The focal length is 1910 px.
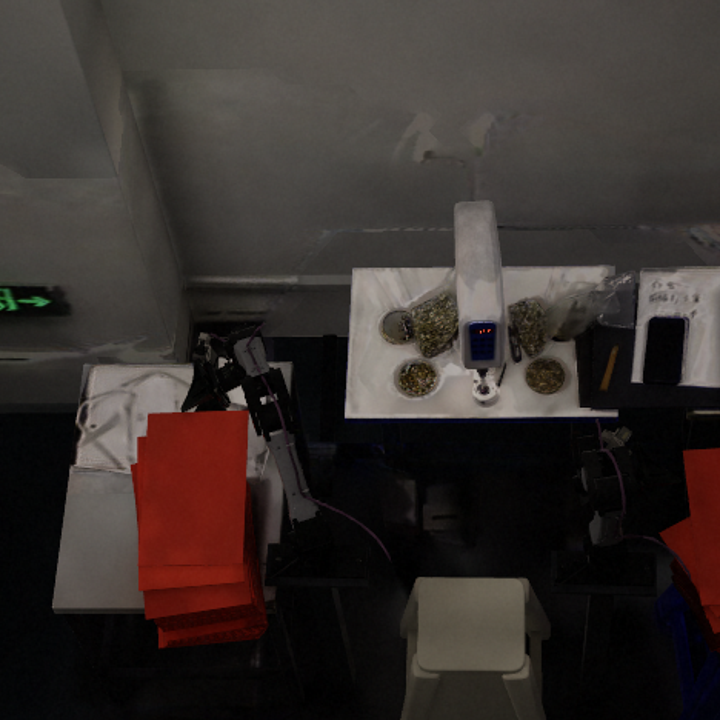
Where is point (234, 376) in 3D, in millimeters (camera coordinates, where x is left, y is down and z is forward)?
(280, 36, 4261)

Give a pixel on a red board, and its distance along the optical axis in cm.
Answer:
(194, 493), 415.4 cm

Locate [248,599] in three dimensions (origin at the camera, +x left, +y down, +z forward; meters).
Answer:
(0.236, 0.506, 4.031)

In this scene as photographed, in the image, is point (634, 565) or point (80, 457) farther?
point (80, 457)

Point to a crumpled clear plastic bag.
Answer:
(619,297)

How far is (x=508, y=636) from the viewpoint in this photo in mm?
4378

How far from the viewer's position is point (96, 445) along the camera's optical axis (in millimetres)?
4426

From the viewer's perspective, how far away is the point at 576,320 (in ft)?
14.343

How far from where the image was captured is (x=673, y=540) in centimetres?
412.5

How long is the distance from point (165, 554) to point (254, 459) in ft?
1.278

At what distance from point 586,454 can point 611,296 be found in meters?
0.694

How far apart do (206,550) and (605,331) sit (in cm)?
104.8

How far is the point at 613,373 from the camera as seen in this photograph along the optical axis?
432.0 cm

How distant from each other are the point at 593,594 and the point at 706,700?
0.535 meters

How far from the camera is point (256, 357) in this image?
4.106 m

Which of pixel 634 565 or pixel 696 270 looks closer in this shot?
pixel 634 565

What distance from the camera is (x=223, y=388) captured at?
426.8 cm

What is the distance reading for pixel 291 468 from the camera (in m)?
4.035

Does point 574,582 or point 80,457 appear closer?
point 574,582
